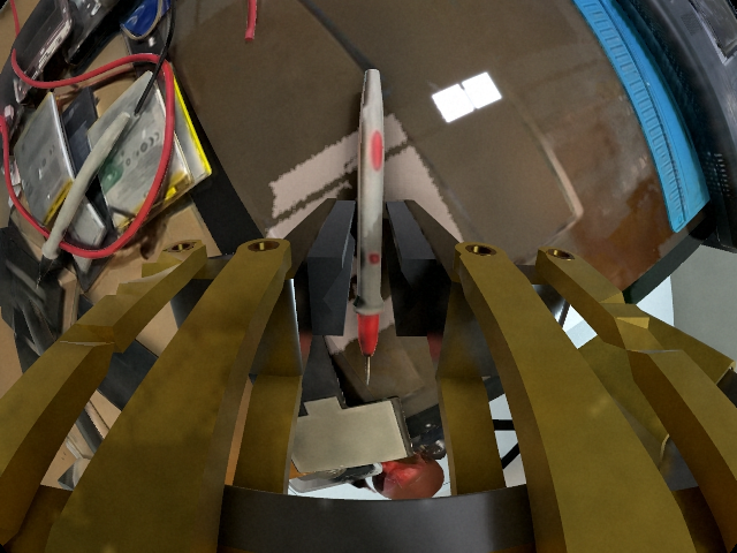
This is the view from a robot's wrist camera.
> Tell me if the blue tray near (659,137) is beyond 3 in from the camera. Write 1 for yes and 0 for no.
1
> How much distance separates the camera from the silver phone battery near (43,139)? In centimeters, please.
11.3 cm
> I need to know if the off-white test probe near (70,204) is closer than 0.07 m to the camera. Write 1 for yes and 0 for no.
0
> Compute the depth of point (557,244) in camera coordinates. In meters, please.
0.149 m
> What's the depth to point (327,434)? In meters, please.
0.174 m
